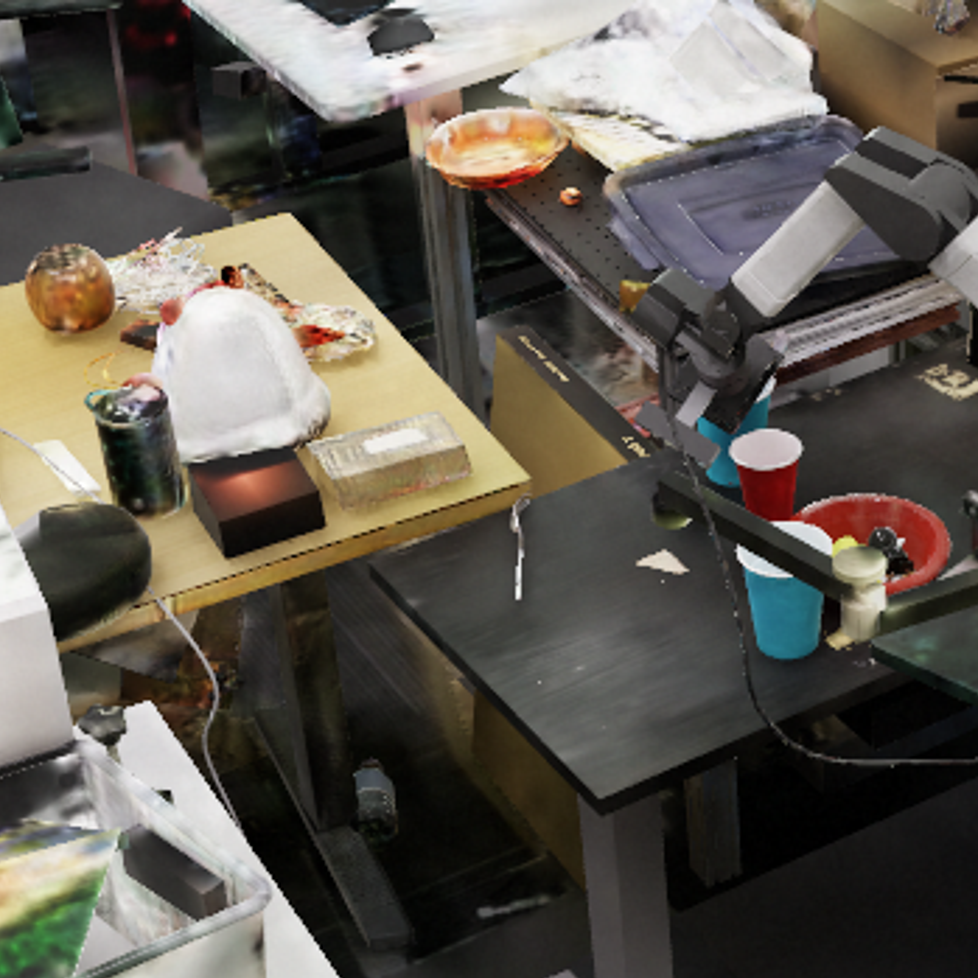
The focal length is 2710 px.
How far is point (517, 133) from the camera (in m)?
3.536
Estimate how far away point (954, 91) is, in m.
3.286
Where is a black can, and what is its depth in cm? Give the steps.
Location: (124, 413)
Endpoints: (122, 387), (156, 521)
Span in pixels = √((156 - 122)² + (521 - 387)²) = 138 px
Actual span ≈ 15.0 cm
Distance = focal length · actual span / span in pixels = 2710 · 15.0 / 138 = 294.6 cm
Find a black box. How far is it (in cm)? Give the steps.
Location: (259, 480)
Endpoints: (196, 515), (310, 478)
Span in pixels = √((310 - 196)² + (515 - 478)²) = 120 px
Actual span ≈ 13.0 cm
Distance = focal length · actual span / span in pixels = 2710 · 13.0 / 120 = 293.6 cm
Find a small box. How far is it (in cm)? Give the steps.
Location: (354, 466)
Endpoints: (321, 479), (459, 439)
Span in pixels = √((459 - 321)² + (479 - 439)²) = 144 px
Actual span ≈ 15.7 cm
Distance = focal length · actual span / span in pixels = 2710 · 15.7 / 144 = 295.5 cm
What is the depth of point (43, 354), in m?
3.279
